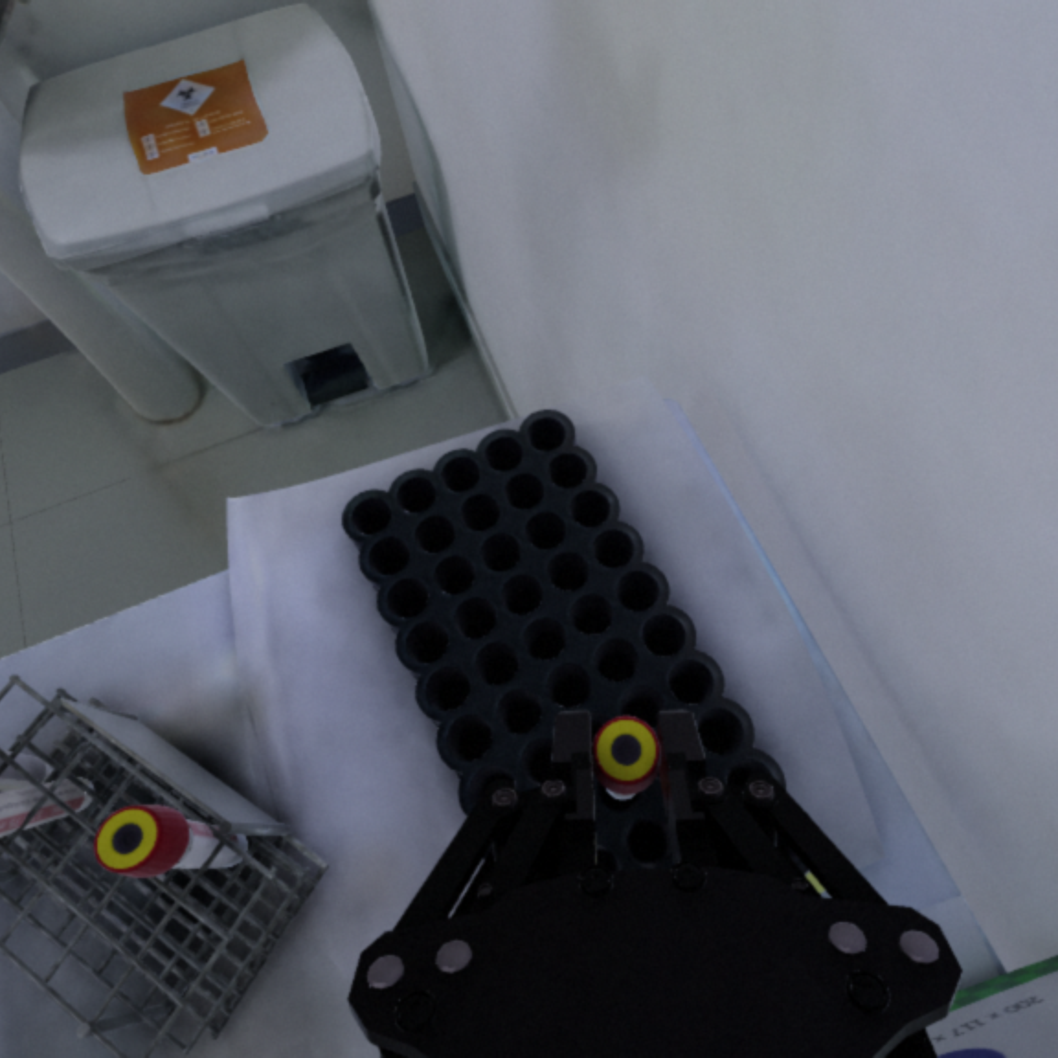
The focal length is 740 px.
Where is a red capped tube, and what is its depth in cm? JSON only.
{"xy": [634, 748], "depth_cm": 16.4}
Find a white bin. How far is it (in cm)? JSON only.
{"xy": [237, 239], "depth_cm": 84.9}
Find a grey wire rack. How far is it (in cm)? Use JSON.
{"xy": [202, 801], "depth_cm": 21.7}
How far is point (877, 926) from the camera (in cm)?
11.4
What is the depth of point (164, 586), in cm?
113.9
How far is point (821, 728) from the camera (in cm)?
25.8
